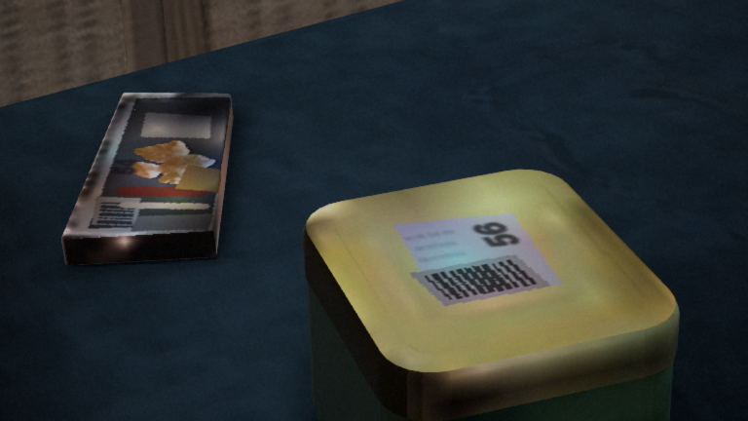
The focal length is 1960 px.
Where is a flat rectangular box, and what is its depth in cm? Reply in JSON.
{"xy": [147, 169], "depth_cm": 60.5}
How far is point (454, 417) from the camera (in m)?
0.434
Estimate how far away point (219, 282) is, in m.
0.567
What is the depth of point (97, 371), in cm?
53.0
